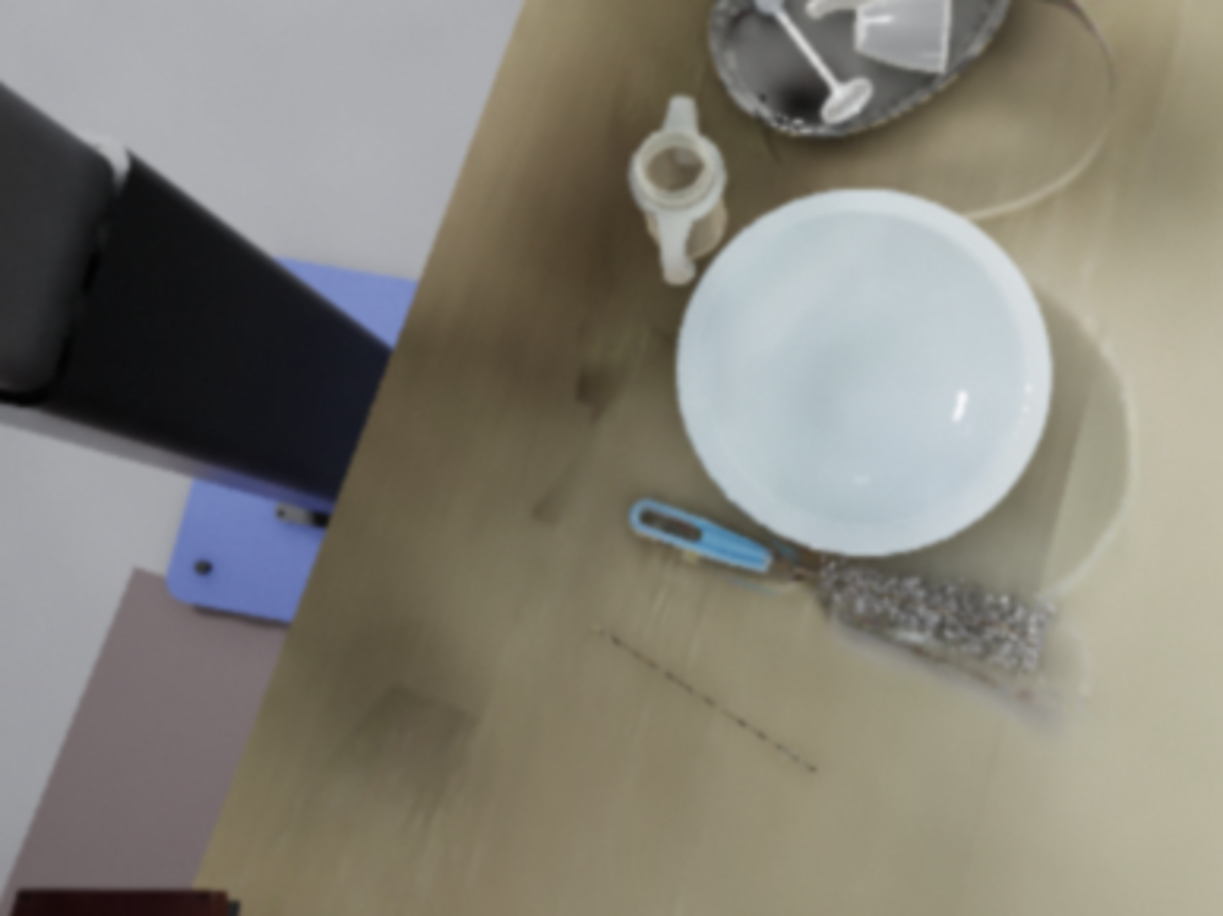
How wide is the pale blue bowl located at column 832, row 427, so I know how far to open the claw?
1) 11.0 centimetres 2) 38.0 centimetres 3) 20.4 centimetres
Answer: 3) 20.4 centimetres
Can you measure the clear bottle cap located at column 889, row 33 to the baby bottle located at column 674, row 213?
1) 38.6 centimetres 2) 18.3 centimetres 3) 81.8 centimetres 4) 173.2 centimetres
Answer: 2) 18.3 centimetres
